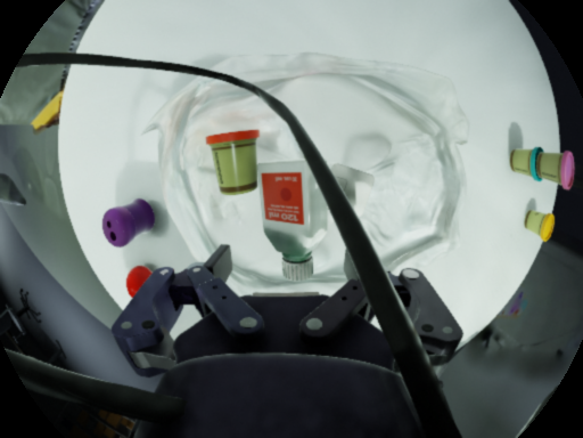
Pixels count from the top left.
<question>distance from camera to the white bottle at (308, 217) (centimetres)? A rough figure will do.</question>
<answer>17 centimetres</answer>
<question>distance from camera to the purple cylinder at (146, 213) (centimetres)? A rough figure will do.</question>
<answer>22 centimetres</answer>
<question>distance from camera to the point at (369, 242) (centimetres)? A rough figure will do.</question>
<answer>4 centimetres</answer>
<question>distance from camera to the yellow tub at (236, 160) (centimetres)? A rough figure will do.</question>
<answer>17 centimetres</answer>
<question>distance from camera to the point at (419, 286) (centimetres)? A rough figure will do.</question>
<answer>9 centimetres</answer>
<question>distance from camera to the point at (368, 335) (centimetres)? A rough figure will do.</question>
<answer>7 centimetres</answer>
